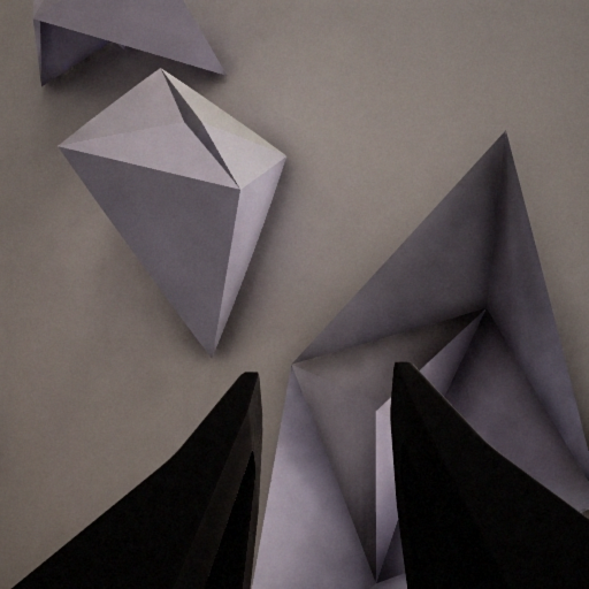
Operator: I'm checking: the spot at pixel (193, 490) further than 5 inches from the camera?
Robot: nope
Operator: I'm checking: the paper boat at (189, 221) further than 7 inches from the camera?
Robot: yep
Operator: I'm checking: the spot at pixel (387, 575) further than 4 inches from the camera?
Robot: yep
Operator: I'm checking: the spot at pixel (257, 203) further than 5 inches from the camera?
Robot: yep
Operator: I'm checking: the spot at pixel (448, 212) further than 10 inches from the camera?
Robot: nope
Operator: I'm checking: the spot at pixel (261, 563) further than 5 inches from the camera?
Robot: yep
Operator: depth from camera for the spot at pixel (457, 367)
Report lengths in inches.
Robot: 8.5 inches
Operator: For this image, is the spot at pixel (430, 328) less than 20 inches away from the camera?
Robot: yep
